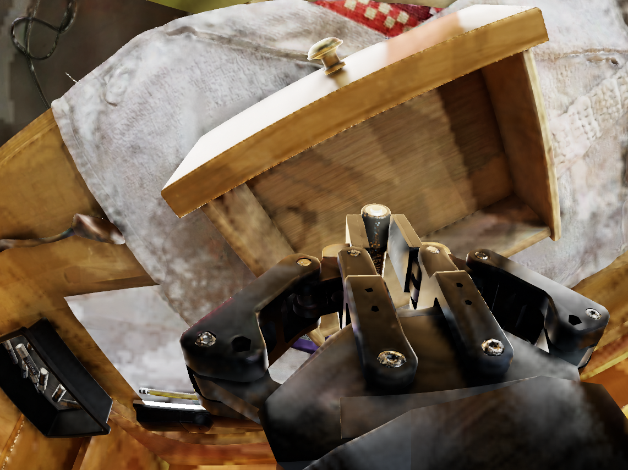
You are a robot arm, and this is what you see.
sideways alignment to the spoon - Left by 23 cm
the spoon camera depth - 26 cm
